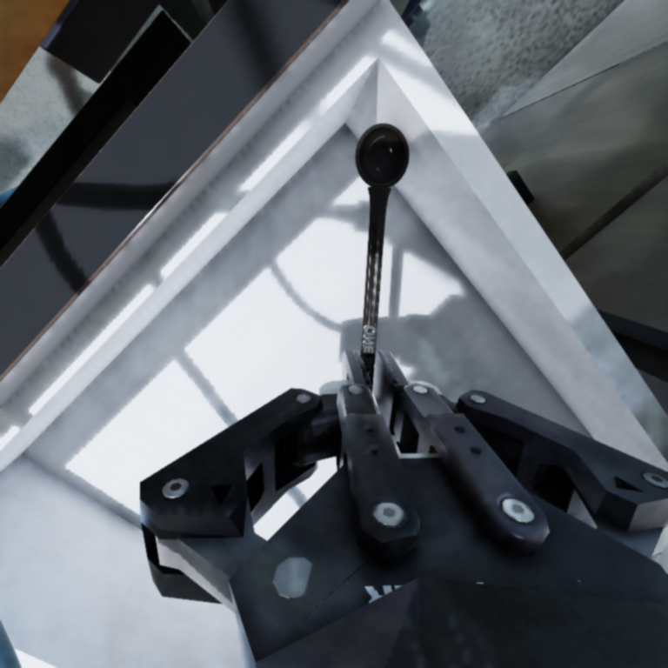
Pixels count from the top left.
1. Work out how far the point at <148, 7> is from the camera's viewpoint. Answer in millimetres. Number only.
601
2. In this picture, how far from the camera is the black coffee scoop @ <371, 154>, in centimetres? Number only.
15.0
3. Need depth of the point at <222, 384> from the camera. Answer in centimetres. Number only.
24.5
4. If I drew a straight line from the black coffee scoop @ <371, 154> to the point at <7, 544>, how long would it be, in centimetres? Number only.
28.6
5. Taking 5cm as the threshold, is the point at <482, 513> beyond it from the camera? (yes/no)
Yes.
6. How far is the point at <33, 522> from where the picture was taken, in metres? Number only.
0.226
